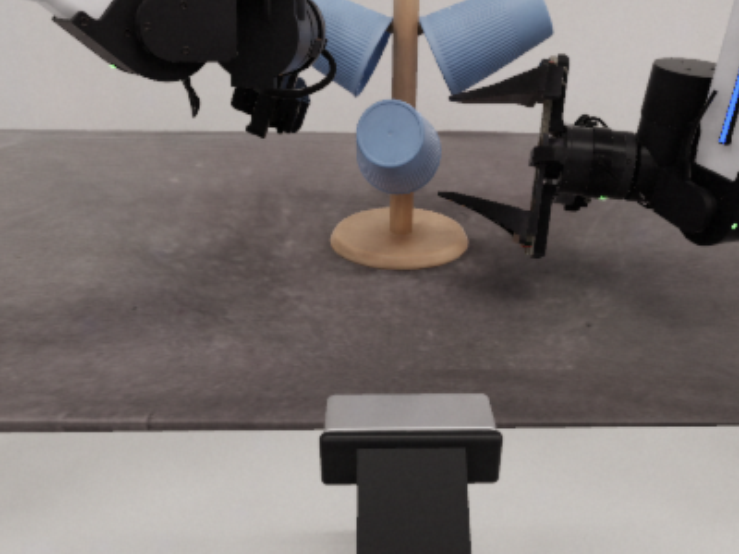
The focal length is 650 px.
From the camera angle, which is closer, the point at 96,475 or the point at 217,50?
the point at 217,50

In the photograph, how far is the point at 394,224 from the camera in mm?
681

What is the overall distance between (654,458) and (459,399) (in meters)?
0.200

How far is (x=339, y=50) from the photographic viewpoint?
1.926 feet

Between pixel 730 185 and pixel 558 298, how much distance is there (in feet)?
0.602

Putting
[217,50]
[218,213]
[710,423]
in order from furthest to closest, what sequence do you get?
[218,213] → [710,423] → [217,50]

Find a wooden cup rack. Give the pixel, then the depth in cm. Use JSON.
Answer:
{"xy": [366, 242], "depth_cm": 66.3}

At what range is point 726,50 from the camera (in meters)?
0.427

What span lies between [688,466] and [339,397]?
249 mm

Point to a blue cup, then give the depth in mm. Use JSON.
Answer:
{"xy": [390, 154], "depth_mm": 522}

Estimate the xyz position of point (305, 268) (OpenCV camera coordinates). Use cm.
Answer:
(-6.2, -0.9, 64.0)

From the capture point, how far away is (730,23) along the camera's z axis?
421 mm

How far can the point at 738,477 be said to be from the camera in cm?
38.6

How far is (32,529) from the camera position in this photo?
14.22 inches

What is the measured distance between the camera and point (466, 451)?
25.4cm

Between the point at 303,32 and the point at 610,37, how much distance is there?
812 mm

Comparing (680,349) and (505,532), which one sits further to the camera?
(680,349)

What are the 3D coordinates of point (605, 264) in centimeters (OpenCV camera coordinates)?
(23.8, -1.3, 64.5)

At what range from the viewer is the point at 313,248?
2.241 feet
